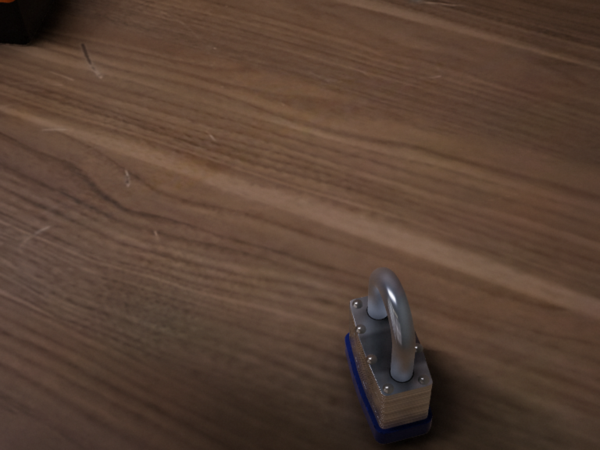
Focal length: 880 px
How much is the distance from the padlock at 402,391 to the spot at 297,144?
18.6 centimeters

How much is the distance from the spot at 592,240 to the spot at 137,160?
24.3 centimeters

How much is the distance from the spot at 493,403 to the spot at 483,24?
26.5 centimeters

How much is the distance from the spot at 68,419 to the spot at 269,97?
22.2 centimeters

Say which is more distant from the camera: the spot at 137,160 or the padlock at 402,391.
the spot at 137,160

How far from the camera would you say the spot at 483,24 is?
54.9 centimeters

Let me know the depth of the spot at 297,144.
48.7 centimeters

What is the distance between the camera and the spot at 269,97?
51.3 centimeters

